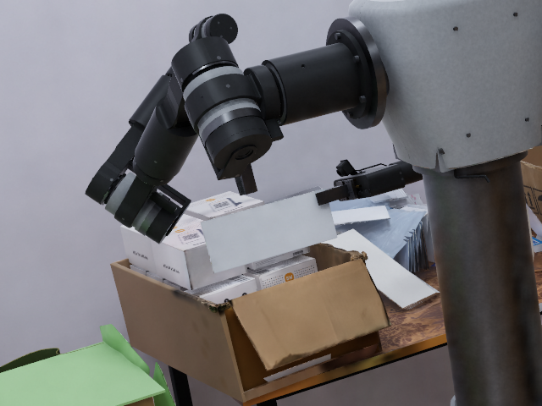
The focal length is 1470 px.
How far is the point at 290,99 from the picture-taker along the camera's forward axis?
2184 millimetres

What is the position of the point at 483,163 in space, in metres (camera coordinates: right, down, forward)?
(0.329, -0.061, 2.286)

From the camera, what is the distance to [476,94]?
224.0 centimetres

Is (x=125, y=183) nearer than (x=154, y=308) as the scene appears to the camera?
Yes

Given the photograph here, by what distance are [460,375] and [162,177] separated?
0.590m

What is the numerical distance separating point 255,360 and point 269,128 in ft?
2.081

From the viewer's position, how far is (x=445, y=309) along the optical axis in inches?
95.40

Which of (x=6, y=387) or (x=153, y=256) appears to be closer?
(x=6, y=387)

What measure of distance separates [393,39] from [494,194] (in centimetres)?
30.7

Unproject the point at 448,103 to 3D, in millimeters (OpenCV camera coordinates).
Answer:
(269, -151, 2231)

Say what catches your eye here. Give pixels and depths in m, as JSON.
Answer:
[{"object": "brown carton", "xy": [344, 315], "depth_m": 2.694}]

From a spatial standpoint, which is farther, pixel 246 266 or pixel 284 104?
pixel 246 266

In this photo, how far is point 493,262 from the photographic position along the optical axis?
2.342 meters

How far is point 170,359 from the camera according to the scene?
9.518 ft

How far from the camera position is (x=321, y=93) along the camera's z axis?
2203 mm

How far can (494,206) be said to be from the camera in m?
2.321

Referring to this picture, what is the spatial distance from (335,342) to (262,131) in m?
0.651

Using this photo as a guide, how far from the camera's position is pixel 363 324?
2.702m
